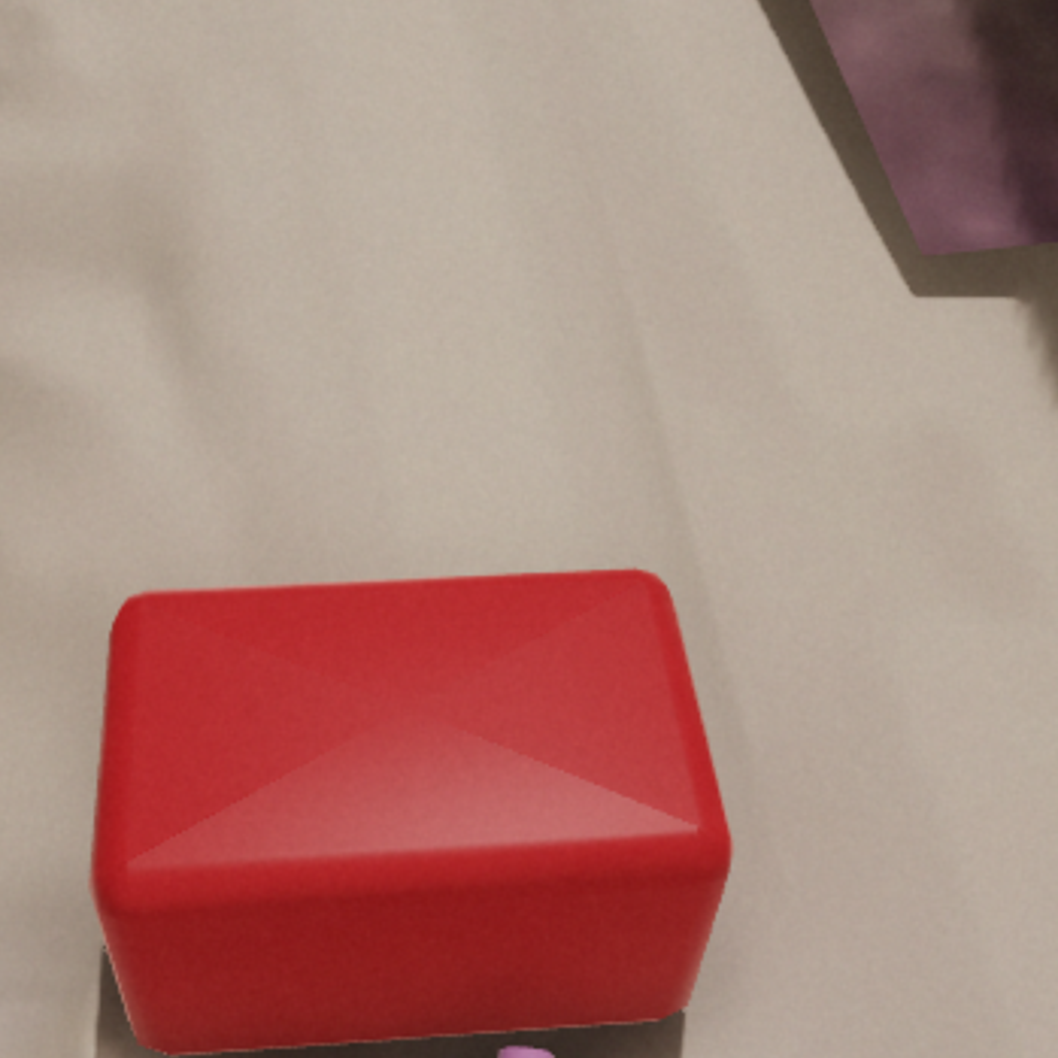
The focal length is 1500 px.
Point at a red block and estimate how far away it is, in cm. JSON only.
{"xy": [583, 874], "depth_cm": 15.9}
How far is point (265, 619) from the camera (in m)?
0.178
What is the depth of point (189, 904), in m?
0.156
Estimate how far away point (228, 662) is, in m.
0.173
